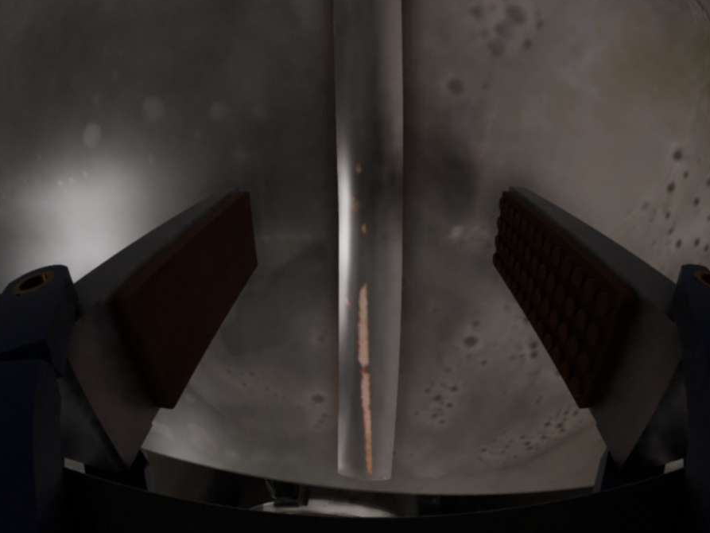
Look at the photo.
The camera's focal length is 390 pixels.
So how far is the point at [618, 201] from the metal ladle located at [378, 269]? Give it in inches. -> 3.2 inches
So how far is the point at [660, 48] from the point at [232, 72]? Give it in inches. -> 5.1 inches
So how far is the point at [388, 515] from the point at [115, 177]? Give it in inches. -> 16.0 inches
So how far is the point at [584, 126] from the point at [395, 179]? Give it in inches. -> 2.4 inches
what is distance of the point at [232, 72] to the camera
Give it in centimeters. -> 9.4 centimeters
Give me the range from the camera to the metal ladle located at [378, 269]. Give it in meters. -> 0.100 meters
